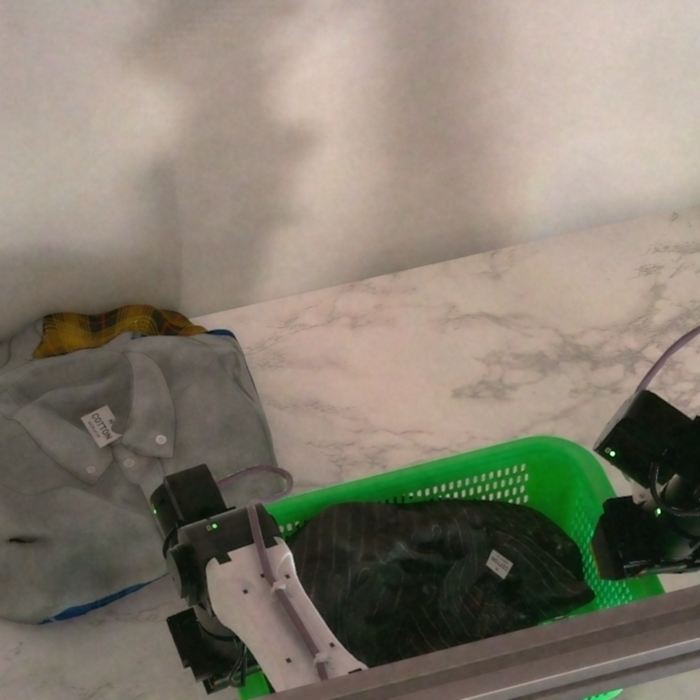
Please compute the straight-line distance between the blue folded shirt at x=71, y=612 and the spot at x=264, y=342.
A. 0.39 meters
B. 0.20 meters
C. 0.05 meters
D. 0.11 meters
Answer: A.
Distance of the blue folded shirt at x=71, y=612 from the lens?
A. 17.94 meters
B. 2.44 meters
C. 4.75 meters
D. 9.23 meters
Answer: B.
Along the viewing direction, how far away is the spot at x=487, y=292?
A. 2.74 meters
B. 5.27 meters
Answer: A.
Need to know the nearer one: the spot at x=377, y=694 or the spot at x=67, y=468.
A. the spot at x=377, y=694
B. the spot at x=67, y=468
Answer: A.
